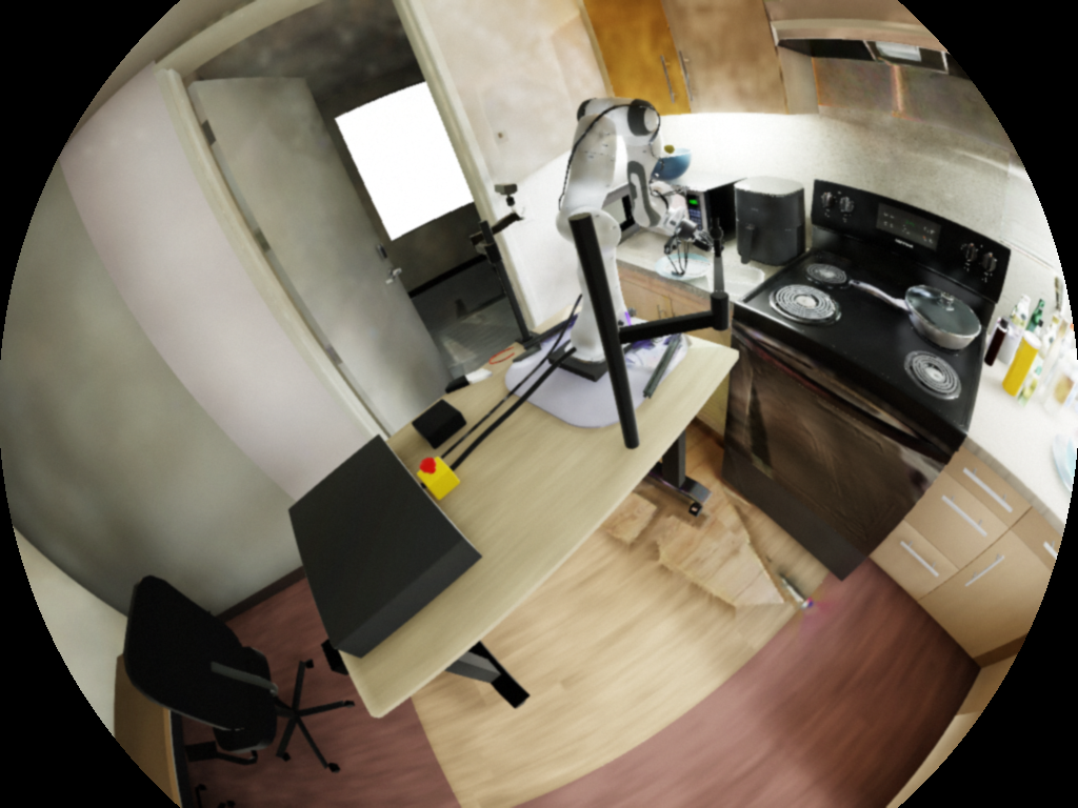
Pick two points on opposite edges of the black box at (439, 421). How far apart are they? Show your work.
Physical span ≈ 12.2 cm
Endpoints: (422, 436), (456, 408)
Span in pixels = √((456 - 422)² + (436 - 408)²) = 44 px
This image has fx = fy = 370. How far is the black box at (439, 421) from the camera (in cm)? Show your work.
Depth = focal length × physical span / span in pixels = 370 × 12.2 / 44 = 102.6 cm
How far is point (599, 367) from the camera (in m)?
0.981
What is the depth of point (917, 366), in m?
0.584
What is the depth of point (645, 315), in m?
1.652
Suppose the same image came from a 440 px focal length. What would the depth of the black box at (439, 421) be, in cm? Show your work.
Depth = focal length × physical span / span in pixels = 440 × 12.2 / 44 = 122.0 cm
